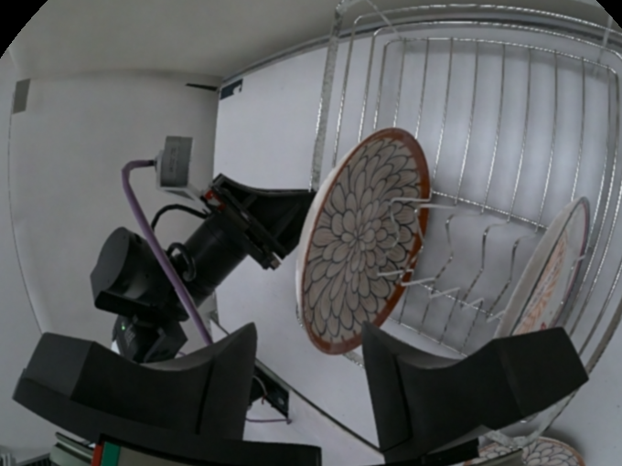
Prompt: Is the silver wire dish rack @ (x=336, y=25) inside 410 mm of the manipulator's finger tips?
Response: yes

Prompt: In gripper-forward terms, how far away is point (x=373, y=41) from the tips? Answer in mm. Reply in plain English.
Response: The along-axis distance from the fingertips to point (x=373, y=41) works out to 271 mm.

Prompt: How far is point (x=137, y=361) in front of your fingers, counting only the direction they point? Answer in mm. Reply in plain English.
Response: The fingertips would draw even with point (x=137, y=361) after a forward move of 16 mm.

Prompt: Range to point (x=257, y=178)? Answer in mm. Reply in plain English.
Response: The distance between the lens and point (x=257, y=178) is 511 mm.

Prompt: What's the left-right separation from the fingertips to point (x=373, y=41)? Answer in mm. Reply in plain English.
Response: To be in line with point (x=373, y=41), the fingertips should slide 80 mm to the right.

